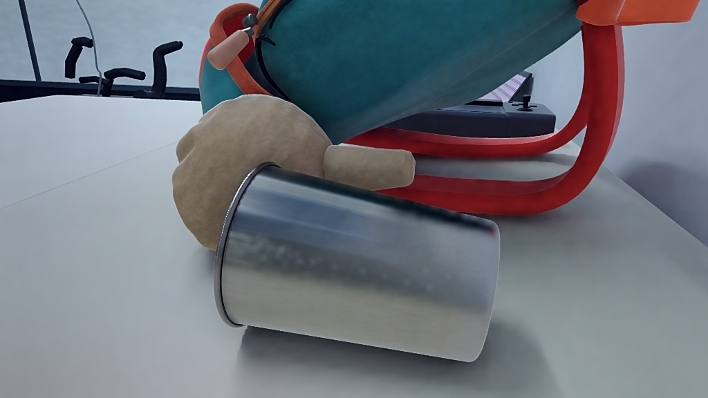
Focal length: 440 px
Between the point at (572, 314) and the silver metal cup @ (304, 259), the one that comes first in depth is the silver metal cup @ (304, 259).
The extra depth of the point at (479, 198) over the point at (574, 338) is 11 cm.
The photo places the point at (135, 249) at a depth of 22 cm.
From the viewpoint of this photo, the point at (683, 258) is 22 cm away.
